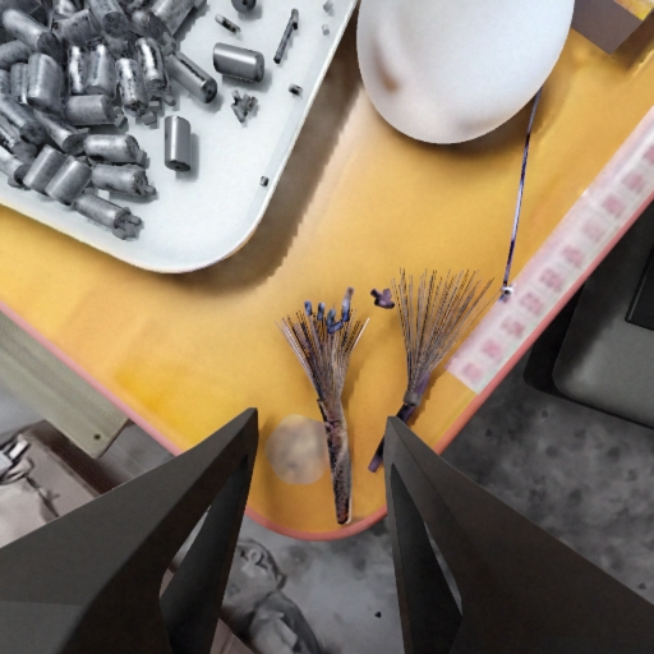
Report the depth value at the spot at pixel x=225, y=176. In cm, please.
12.0cm
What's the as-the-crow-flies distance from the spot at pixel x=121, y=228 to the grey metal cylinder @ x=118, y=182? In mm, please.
15mm
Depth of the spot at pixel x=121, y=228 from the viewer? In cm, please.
11.8cm
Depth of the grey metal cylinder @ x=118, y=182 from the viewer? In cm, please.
11.4cm
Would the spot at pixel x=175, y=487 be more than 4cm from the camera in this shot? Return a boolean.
true
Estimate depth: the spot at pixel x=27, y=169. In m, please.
0.118m
